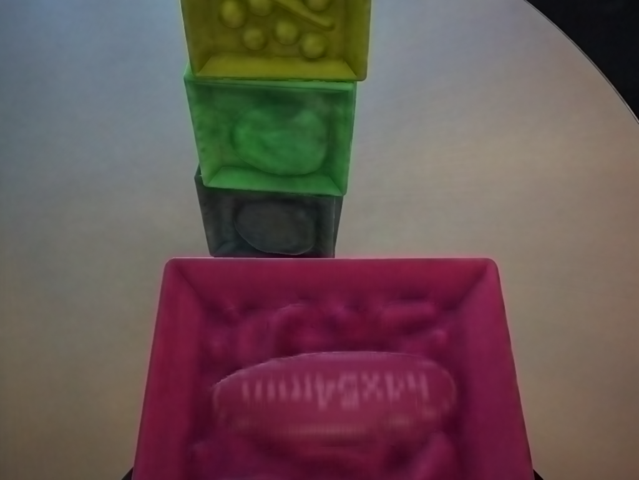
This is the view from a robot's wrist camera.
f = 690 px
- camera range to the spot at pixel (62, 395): 38 cm
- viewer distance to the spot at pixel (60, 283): 43 cm
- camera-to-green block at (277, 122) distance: 23 cm
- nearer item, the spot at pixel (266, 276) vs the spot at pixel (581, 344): The spot at pixel (266, 276)
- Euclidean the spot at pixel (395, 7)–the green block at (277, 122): 41 cm
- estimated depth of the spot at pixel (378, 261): 11 cm
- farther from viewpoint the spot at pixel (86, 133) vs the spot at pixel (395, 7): The spot at pixel (395, 7)
